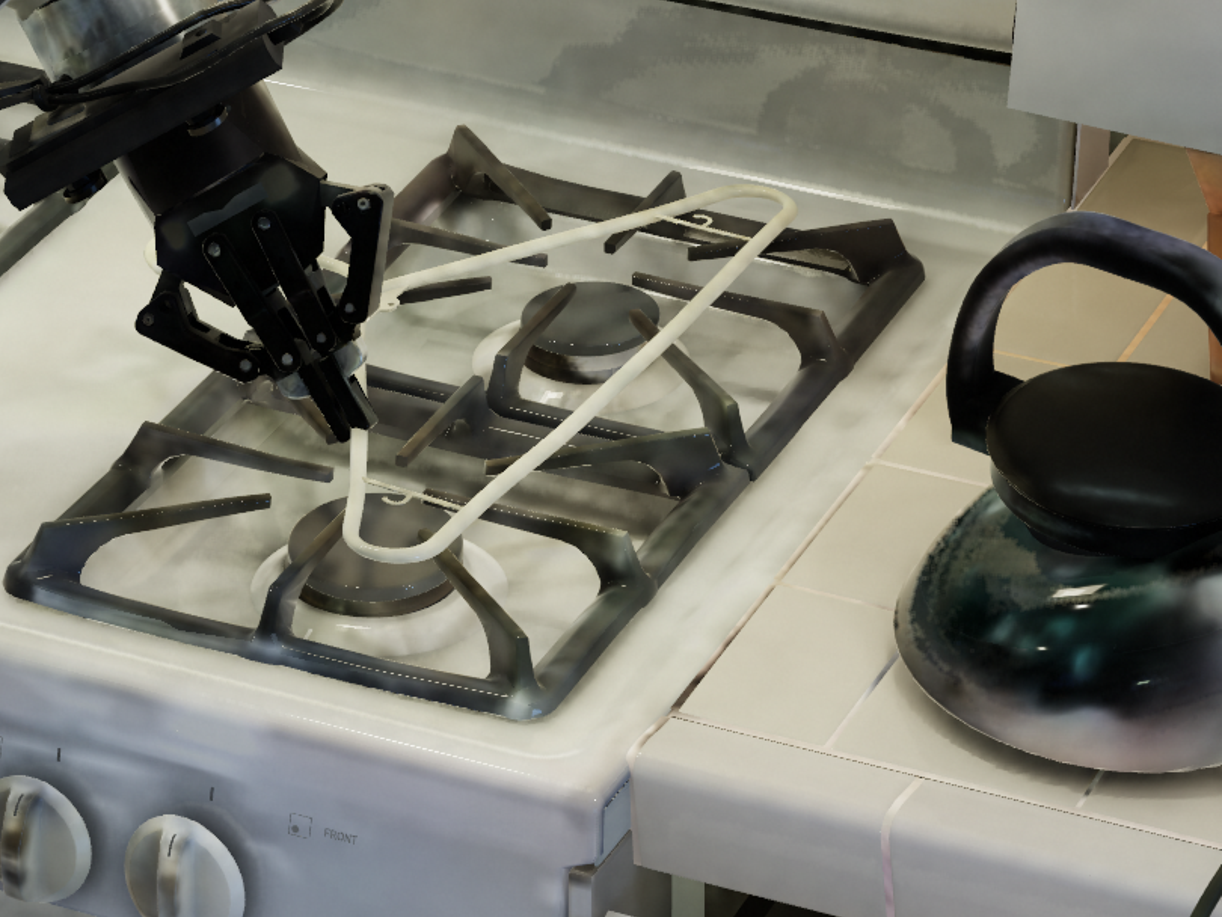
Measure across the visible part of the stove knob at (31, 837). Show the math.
Actual size ≈ 5.7 cm
Edge pixels: (2, 778), (62, 898)
Apparent size = √((62 − 2)² + (898 − 778)²) = 134 px
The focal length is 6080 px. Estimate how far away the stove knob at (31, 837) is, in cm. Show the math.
Depth = focal length × actual size / apparent size = 6080 × 5.7 / 134 = 258.6 cm
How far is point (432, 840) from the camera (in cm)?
252.5
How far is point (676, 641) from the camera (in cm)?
259.6
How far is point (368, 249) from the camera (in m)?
2.636
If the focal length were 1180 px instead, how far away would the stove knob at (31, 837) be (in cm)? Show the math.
Depth = focal length × actual size / apparent size = 1180 × 5.7 / 134 = 50.2 cm
